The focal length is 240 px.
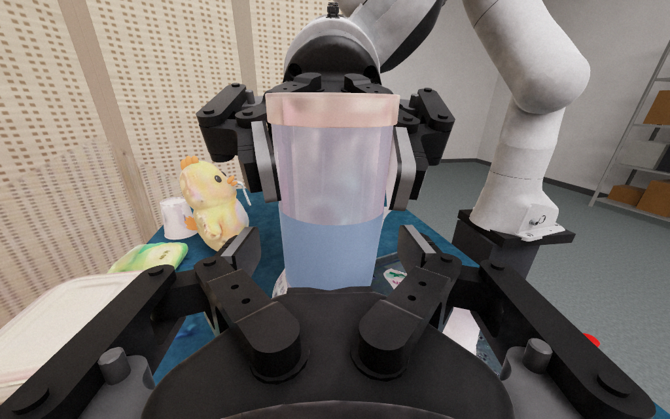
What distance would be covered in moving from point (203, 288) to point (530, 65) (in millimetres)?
624

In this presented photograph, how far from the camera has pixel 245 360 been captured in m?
0.06

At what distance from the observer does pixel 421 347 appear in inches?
2.50

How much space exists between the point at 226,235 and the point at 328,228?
437mm

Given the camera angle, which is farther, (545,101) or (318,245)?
(545,101)

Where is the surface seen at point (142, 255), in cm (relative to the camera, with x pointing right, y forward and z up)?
(-35.7, 44.6, -8.5)

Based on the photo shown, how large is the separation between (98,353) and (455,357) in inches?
3.56

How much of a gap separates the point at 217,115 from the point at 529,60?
593 millimetres

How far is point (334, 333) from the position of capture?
0.07m

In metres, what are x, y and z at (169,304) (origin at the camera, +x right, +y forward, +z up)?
(-0.065, 0.094, -0.037)

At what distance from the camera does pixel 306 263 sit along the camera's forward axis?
0.364ft

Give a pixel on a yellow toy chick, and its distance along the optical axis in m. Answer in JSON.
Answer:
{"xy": [211, 222], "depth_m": 0.458}

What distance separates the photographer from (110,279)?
13.73 inches

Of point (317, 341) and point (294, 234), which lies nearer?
point (317, 341)

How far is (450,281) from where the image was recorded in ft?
0.28

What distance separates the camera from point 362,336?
57 mm

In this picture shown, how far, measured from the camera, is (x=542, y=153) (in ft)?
1.72

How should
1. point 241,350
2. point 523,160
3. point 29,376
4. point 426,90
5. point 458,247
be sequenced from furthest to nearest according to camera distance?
point 458,247, point 523,160, point 29,376, point 426,90, point 241,350
